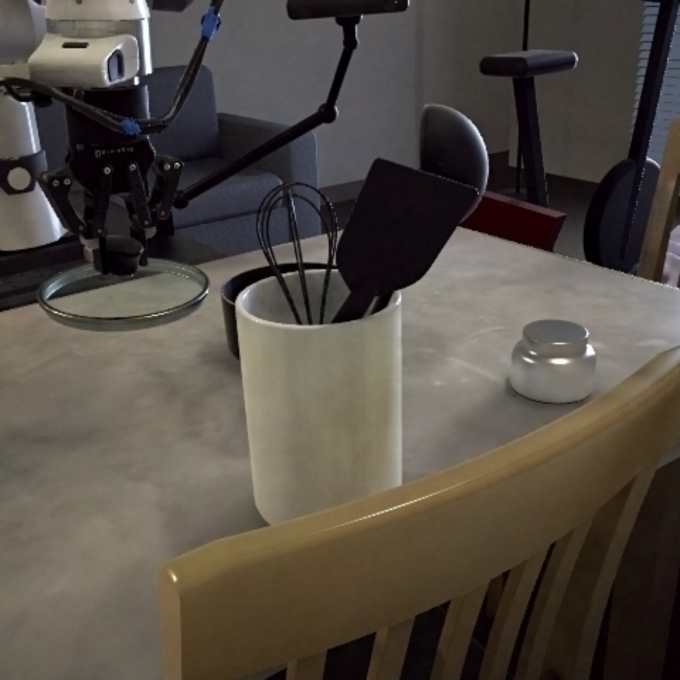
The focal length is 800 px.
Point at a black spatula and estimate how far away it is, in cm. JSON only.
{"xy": [386, 237], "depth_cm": 50.2}
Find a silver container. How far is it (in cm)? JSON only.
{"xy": [560, 333], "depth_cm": 79.2}
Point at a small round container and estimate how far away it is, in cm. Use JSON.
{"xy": [564, 380], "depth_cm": 77.7}
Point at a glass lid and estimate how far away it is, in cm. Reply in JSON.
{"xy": [123, 291], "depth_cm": 75.2}
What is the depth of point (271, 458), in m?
0.592
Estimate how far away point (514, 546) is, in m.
0.492
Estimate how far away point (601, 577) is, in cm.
68.1
